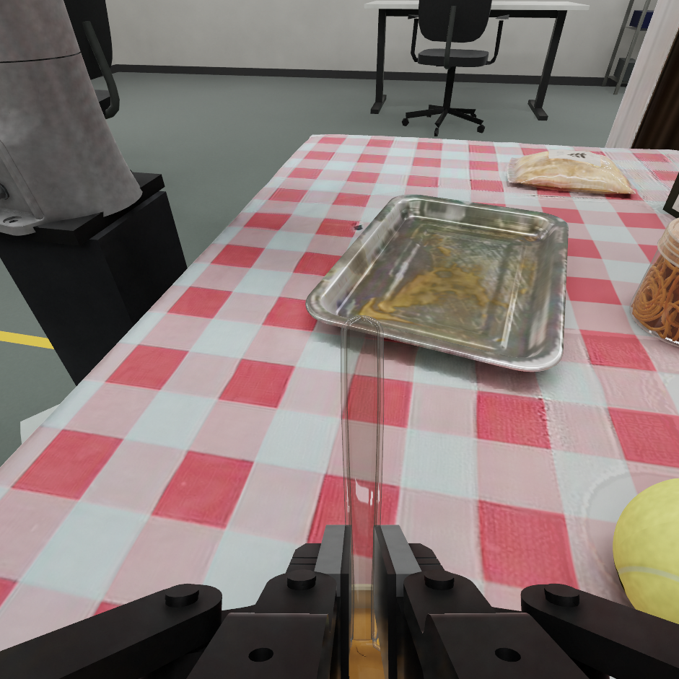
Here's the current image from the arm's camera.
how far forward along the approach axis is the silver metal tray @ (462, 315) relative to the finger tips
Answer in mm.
Roughly 221 mm.
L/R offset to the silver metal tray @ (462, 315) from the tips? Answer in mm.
87 mm to the right.
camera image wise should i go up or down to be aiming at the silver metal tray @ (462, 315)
Up.
